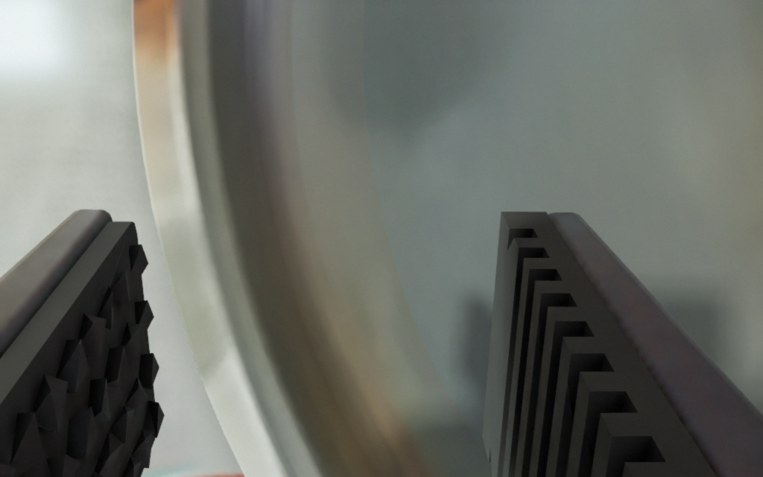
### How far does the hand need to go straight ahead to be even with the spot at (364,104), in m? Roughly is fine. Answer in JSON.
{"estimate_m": 0.15}

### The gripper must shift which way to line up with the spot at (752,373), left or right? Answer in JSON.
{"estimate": "right"}

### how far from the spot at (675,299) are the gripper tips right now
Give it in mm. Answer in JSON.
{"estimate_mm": 180}

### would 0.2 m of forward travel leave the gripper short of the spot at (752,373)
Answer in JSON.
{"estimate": false}

